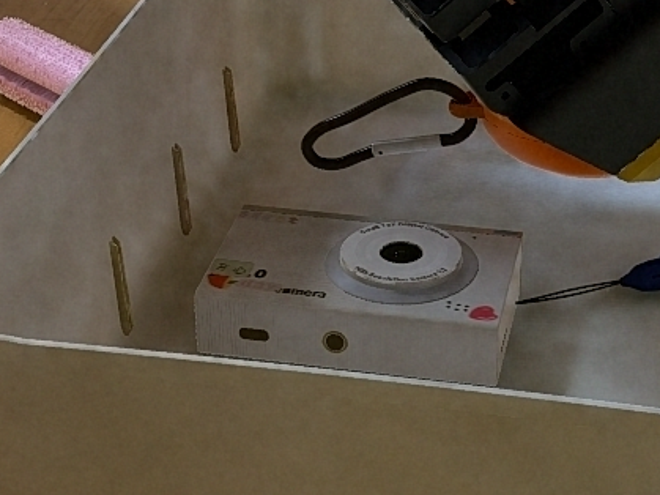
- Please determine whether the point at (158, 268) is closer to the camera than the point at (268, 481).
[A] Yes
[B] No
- [B]
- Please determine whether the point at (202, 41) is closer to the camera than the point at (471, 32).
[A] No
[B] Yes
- [A]
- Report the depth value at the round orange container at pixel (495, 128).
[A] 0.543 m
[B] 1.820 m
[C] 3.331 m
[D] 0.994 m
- [A]
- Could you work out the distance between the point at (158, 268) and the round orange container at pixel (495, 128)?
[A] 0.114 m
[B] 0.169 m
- [A]
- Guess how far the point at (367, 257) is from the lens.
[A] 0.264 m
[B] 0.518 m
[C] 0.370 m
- [B]
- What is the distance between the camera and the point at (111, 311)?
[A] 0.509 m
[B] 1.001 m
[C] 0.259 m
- [A]
